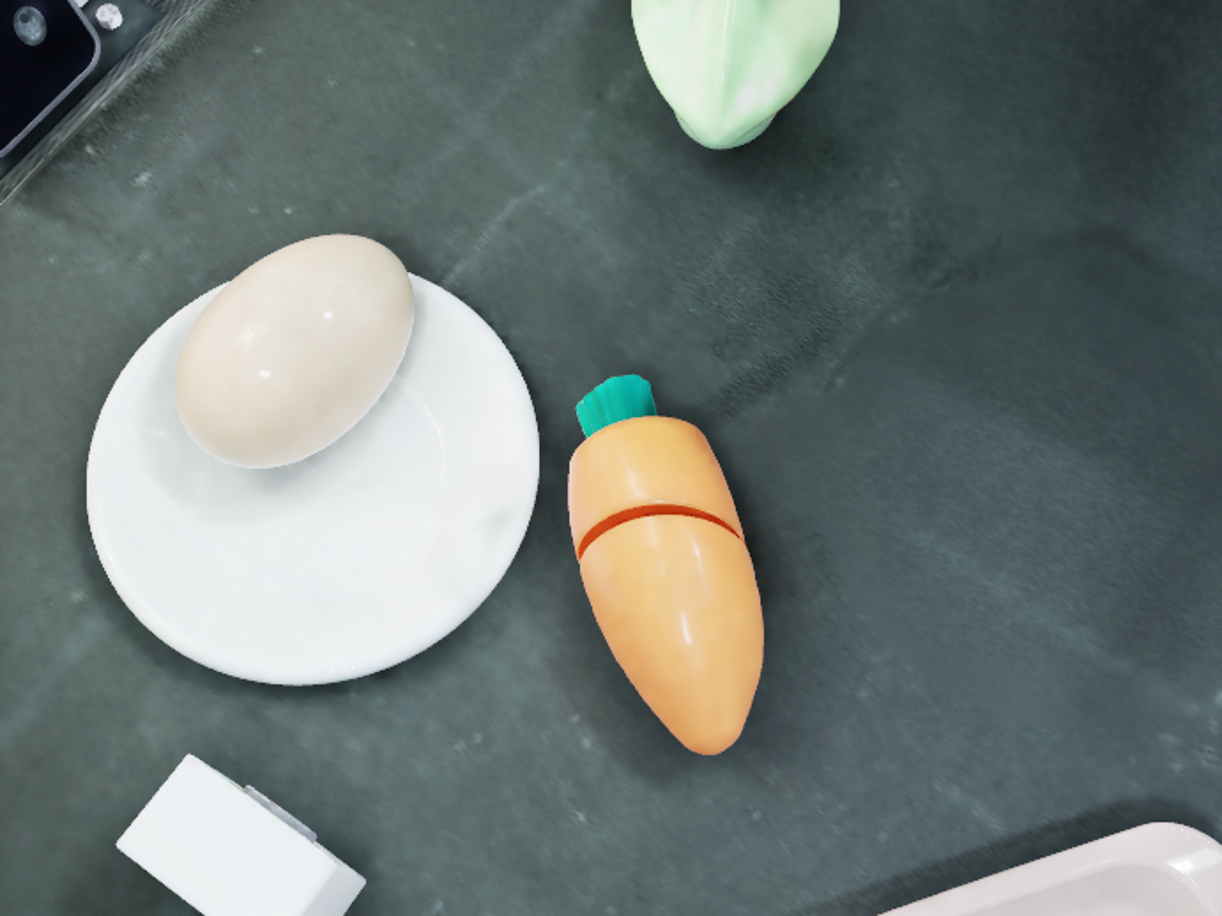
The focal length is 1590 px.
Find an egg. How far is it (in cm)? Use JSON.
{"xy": [289, 354], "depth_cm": 33.1}
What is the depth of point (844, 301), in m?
0.38
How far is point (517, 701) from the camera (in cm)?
34.6
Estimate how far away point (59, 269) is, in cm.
38.2
